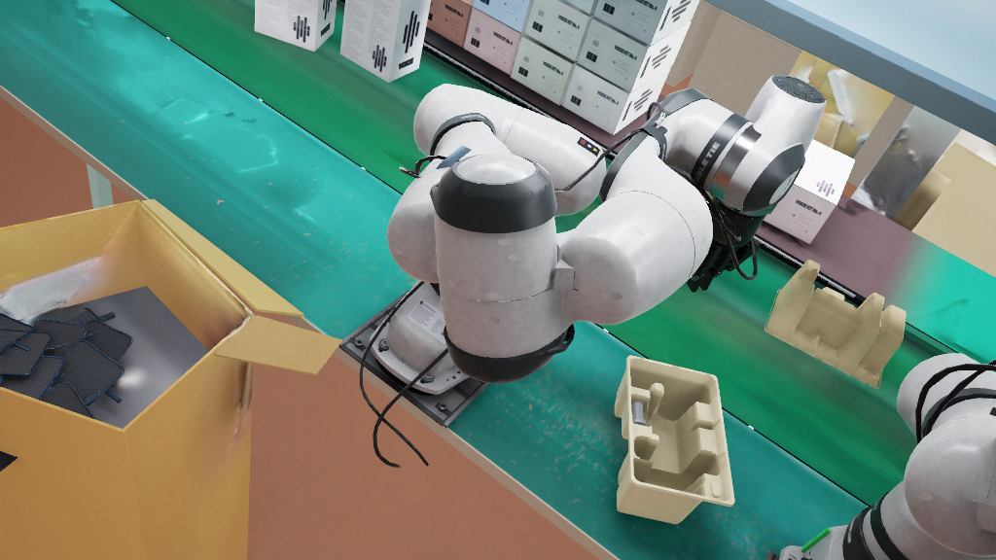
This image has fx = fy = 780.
Estimate how far the closed pale green box at (549, 66) lies from the tan tray at (690, 420) in the physical scene. (in cm) Round it. Don't use digits.

ninety-six centimetres

how long is the thing, the tan tray at (690, 420)
(in cm) Round it. Don't use digits.

twenty-three centimetres

Which is farther away in this picture, the closed pale green box at (549, 66) or the tan tray at (690, 420)?

the closed pale green box

